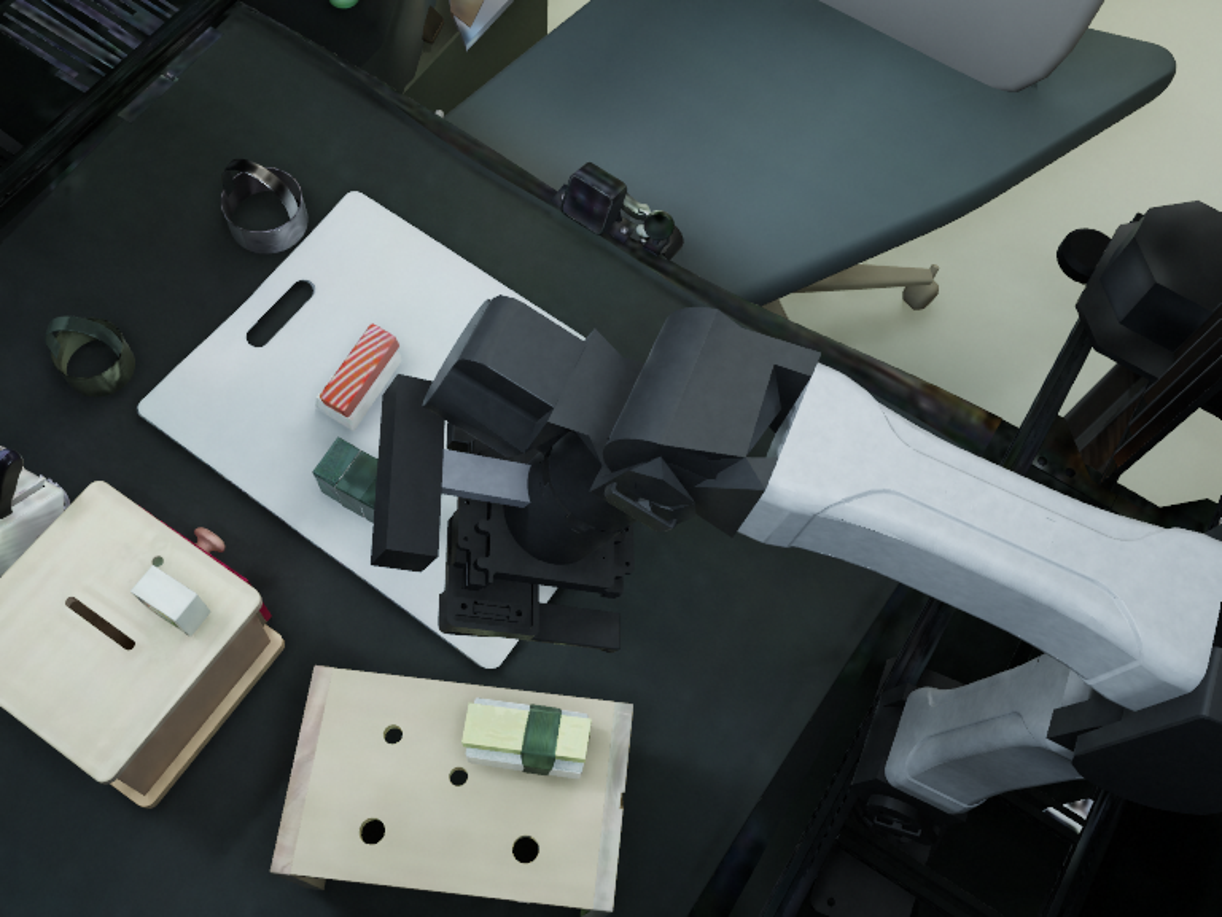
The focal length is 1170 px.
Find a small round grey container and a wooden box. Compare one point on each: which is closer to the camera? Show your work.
Small round grey container: pixel (285, 190), depth ≈ 98.1 cm
Wooden box: pixel (136, 728), depth ≈ 74.4 cm
Depths: 74.4 < 98.1
Closer: wooden box
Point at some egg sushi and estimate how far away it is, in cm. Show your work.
Position in the image: (538, 750)
Edge pixels: (464, 727), (587, 747)
Apparent span = sqrt((587 - 464)^2 + (747 - 727)^2) = 125 px
Actual span ≈ 7.5 cm
Depth = focal length * actual span / apparent span = 1170 * 7.5 / 125 = 70.2 cm
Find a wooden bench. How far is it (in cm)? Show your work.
Position in the image: (433, 857)
Edge pixels: (291, 774), (621, 814)
Apparent span = sqrt((621 - 291)^2 + (814 - 774)^2) = 332 px
Actual span ≈ 20.6 cm
Depth = focal length * actual span / apparent span = 1170 * 20.6 / 332 = 72.6 cm
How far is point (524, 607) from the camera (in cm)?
60.9
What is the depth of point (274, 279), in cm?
100.4
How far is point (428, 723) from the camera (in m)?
0.742
